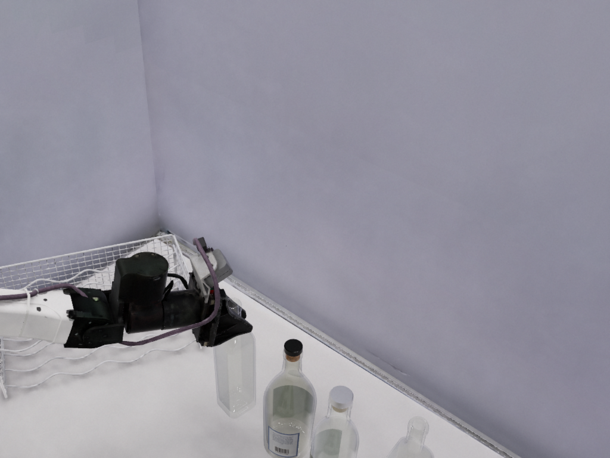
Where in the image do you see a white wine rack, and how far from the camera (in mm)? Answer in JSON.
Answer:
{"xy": [182, 259], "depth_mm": 1343}

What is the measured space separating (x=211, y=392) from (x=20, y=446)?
0.342 metres

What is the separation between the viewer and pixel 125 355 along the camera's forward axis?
1.333 meters

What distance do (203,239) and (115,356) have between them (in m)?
0.482

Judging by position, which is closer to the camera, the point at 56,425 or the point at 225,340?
the point at 225,340

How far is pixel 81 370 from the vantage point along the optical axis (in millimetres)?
1296

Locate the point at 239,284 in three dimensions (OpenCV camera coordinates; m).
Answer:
(-0.154, 0.130, 1.556)

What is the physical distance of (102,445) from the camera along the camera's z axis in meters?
1.166

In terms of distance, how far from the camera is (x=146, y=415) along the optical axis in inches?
48.03

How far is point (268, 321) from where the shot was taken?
4.695ft

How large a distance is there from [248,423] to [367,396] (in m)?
0.234

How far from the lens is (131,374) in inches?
50.95

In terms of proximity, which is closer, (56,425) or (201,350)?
(56,425)

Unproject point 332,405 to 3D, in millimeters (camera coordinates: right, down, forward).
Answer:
(41, 258, 977)

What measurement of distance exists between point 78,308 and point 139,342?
0.107 metres

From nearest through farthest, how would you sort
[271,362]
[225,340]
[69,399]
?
1. [225,340]
2. [69,399]
3. [271,362]

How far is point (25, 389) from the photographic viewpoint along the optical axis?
1252 mm

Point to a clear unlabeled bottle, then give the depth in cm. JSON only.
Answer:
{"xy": [233, 376], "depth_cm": 111.9}

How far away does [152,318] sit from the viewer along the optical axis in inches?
38.50
